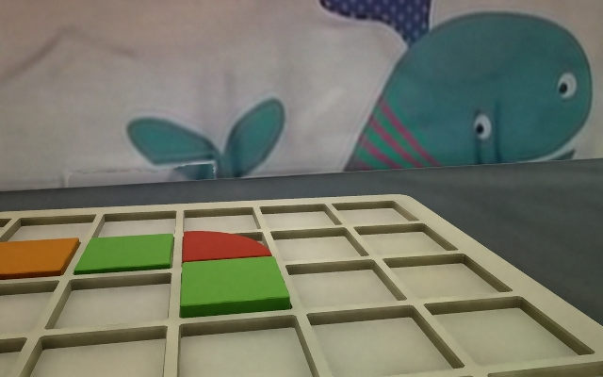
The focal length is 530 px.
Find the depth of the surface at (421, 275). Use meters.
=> 0.155 metres, roughly.
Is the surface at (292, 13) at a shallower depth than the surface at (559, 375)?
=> no
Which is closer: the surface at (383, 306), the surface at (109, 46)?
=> Looks like the surface at (383, 306).
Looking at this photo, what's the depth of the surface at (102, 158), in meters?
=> The depth is 0.269 metres.
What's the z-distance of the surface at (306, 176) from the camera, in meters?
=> The surface at (306, 176) sits about 0.290 metres away.
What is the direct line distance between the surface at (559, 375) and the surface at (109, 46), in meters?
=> The distance is about 0.238 metres.
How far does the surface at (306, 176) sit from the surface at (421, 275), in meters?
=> Roughly 0.143 metres in a straight line.
